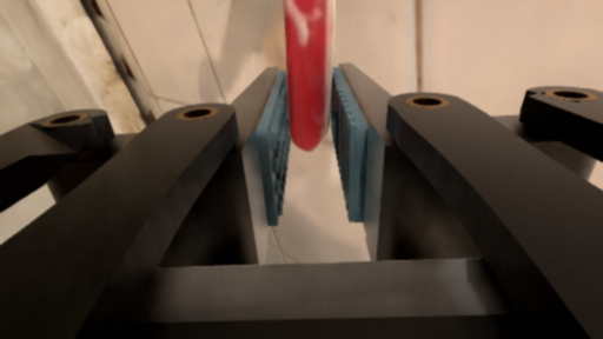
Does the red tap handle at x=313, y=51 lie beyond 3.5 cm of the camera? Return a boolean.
true

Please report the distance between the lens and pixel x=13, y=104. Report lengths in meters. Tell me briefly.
The range from the camera to pixel x=13, y=104 is 0.493 m.

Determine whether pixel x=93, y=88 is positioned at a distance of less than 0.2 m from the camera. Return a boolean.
false

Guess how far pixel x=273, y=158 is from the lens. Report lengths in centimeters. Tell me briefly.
The distance from the camera to pixel x=273, y=158 is 6.3 cm.

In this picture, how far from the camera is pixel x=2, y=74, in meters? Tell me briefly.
The range from the camera to pixel x=2, y=74 is 0.477 m.

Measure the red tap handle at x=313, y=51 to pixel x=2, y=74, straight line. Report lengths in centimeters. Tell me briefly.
Going straight from the red tap handle at x=313, y=51 to pixel x=2, y=74 covers 61.0 cm.

